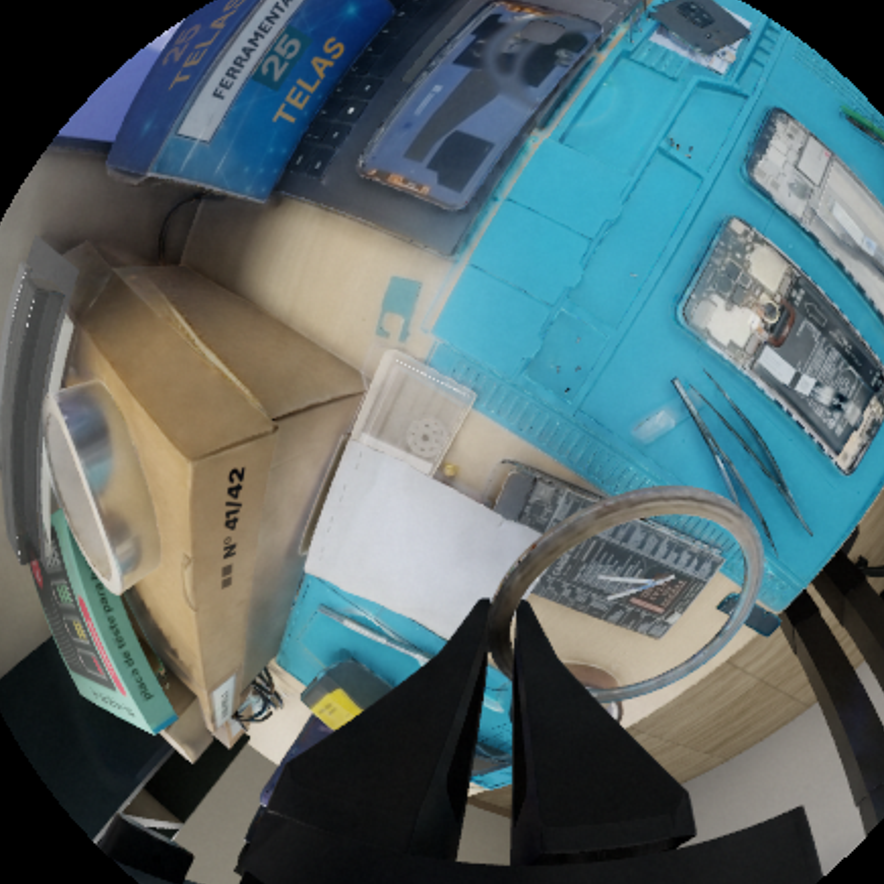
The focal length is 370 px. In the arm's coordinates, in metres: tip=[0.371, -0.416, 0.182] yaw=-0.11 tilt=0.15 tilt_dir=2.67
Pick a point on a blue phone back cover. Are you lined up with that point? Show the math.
Blue phone back cover: at (470, 112)
Spot straight below the gripper: (537, 485)
Offset right in the image ~ -0.034 m
Offset up in the image ~ 0.208 m
Image right, in the arm's axes = (cos(yaw), sin(yaw)) = (cos(-0.11), sin(-0.11)) = (0.994, -0.110)
Image up, in the arm's axes = (-sin(yaw), cos(yaw)) = (0.110, 0.994)
Move = offset right * image right + offset up * image up = -0.034 * (0.994, -0.110) + 0.208 * (0.110, 0.994) = (-0.011, 0.210) m
New position = tip + move = (0.371, -0.416) + (-0.011, 0.210) = (0.360, -0.206) m
Length of the move = sqrt((-0.011)**2 + 0.210**2) = 0.210 m
Lined up (within 0.02 m)? 0.210 >= 0.02, so no
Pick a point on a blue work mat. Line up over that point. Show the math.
Blue work mat: at (584, 259)
Spot straight below the gripper: (537, 485)
Offset right in the image ~ 0.020 m
Offset up in the image ~ 0.118 m
Image right, in the arm's axes = (cos(yaw), sin(yaw)) = (cos(-0.11), sin(-0.11)) = (0.994, -0.110)
Image up, in the arm's axes = (-sin(yaw), cos(yaw)) = (0.110, 0.994)
Move = offset right * image right + offset up * image up = 0.020 * (0.994, -0.110) + 0.118 * (0.110, 0.994) = (0.033, 0.115) m
New position = tip + move = (0.371, -0.416) + (0.033, 0.115) = (0.404, -0.301) m
Length of the move = sqrt(0.033**2 + 0.115**2) = 0.120 m
Lined up to begin with (within 0.02 m)? 0.120 >= 0.02, so no
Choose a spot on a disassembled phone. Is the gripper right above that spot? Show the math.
Disassembled phone: at (848, 387)
Spot straight below the gripper: (537, 485)
Offset right in the image ~ 0.186 m
Offset up in the image ~ 0.073 m
Image right, in the arm's axes = (cos(yaw), sin(yaw)) = (cos(-0.11), sin(-0.11)) = (0.994, -0.110)
Image up, in the arm's axes = (-sin(yaw), cos(yaw)) = (0.110, 0.994)
Move = offset right * image right + offset up * image up = 0.186 * (0.994, -0.110) + 0.073 * (0.110, 0.994) = (0.193, 0.052) m
New position = tip + move = (0.371, -0.416) + (0.193, 0.052) = (0.564, -0.364) m
Length of the move = sqrt(0.193**2 + 0.052**2) = 0.200 m
Lined up (within 0.02 m)? 0.200 >= 0.02, so no
